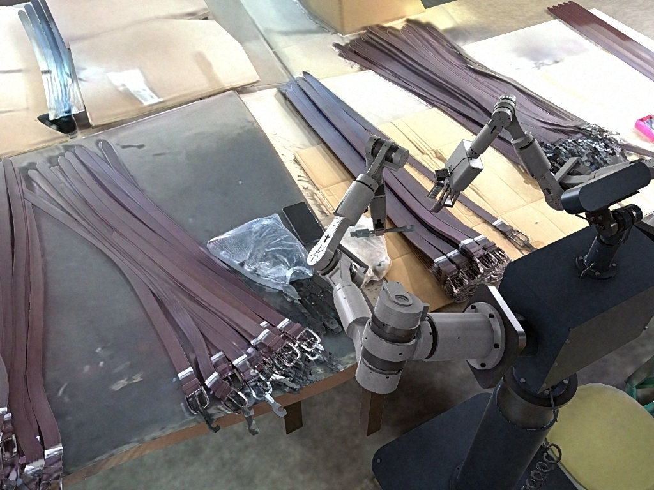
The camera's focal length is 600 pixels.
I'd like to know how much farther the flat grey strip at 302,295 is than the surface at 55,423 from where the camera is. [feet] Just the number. 0.8
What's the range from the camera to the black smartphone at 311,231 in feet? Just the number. 5.8
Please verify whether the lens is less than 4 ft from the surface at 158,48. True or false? false
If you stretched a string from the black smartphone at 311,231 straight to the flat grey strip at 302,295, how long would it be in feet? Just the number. 0.8
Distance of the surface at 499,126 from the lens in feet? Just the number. 4.7
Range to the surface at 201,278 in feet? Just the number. 5.3
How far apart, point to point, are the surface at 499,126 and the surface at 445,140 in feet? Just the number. 2.3
